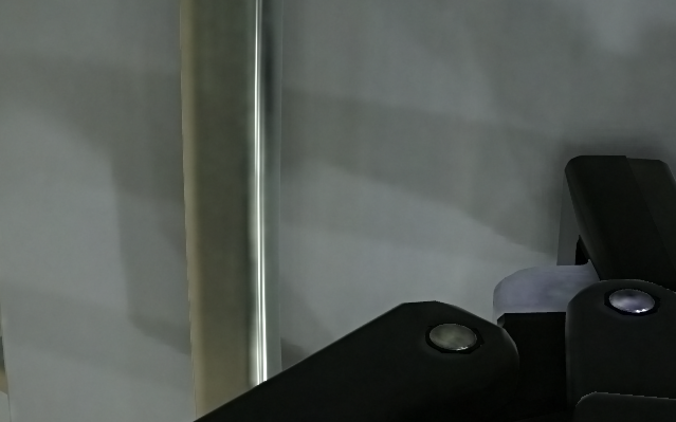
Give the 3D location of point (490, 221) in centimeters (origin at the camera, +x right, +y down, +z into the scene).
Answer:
(2.2, 0.2, 18.6)

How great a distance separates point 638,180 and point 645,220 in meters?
0.012

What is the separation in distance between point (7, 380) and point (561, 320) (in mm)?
168

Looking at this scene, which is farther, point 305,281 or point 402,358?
point 305,281

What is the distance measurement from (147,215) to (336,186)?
1.69 inches

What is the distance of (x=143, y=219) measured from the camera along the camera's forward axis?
0.228 metres

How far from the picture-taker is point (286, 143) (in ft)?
0.664

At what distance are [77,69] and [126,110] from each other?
12mm

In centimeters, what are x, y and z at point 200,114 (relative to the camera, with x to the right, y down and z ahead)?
(-1.8, -1.2, 16.5)

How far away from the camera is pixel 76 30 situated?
219 millimetres

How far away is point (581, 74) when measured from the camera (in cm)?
16.9

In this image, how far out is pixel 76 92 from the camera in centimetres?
22.5

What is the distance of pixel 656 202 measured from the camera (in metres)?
0.151

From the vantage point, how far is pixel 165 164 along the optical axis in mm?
219

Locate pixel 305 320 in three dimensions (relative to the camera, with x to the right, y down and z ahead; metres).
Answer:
(-0.005, 0.018, 0.215)

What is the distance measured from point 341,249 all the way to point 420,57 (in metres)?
0.037

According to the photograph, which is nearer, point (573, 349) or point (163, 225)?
point (573, 349)

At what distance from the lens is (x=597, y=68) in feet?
0.549

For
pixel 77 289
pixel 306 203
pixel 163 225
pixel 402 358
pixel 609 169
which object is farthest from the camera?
pixel 77 289

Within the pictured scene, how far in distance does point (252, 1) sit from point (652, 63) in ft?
0.167

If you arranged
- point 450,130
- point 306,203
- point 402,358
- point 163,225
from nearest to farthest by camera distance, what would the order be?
point 402,358 → point 450,130 → point 306,203 → point 163,225

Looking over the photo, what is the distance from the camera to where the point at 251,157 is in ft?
0.536

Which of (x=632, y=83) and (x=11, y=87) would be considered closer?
(x=632, y=83)
